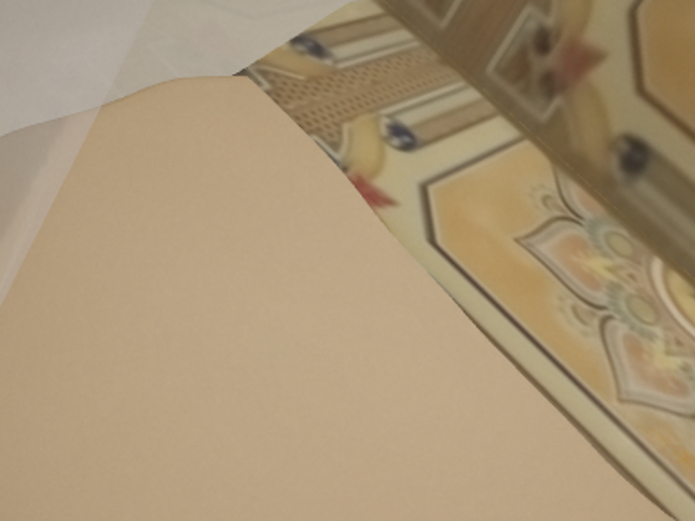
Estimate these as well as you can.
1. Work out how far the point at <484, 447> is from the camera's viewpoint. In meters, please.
0.365 m
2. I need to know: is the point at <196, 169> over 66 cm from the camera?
no
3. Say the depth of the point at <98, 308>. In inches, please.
13.1 in
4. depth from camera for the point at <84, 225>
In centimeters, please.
35.4 cm
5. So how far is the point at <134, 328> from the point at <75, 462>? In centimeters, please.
5.6 cm
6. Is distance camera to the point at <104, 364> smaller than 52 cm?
yes
